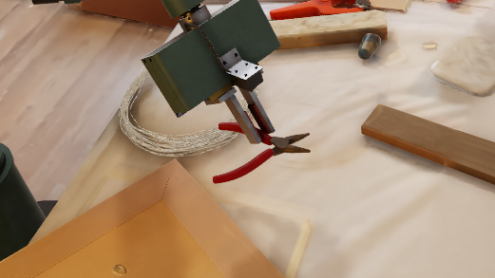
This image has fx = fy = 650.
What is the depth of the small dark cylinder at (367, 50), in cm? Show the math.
Real size ≈ 4.3 cm
Edges: (363, 59), (375, 34)
Apparent size = √((375 - 363)² + (59 - 34)²) = 28 px
Depth = focal length × real size / apparent size = 650 × 4.3 / 28 = 99.8 cm
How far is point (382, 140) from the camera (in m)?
0.81
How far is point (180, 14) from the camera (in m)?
0.74
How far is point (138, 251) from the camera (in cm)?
73.7
